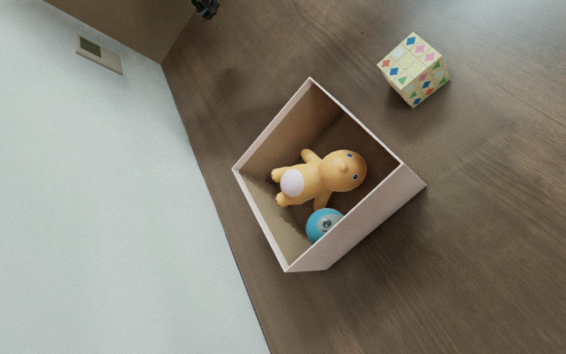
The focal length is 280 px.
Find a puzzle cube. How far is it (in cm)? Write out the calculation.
Location: (409, 62)
Edge pixels: (395, 47), (435, 91)
Apparent span = sqrt((435 - 395)^2 + (91 - 47)^2) = 59 px
Physical span ≈ 7.8 cm
Distance = focal length * physical span / apparent span = 280 * 7.8 / 59 = 37.0 cm
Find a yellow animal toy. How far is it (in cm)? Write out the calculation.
Location: (300, 178)
Edge pixels: (276, 203), (355, 151)
Apparent span = sqrt((355 - 276)^2 + (203 - 151)^2) = 95 px
Physical span ≈ 13.5 cm
Distance = focal length * physical span / apparent span = 280 * 13.5 / 95 = 39.8 cm
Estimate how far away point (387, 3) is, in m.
0.456
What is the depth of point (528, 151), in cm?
30.1
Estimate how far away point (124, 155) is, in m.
0.528
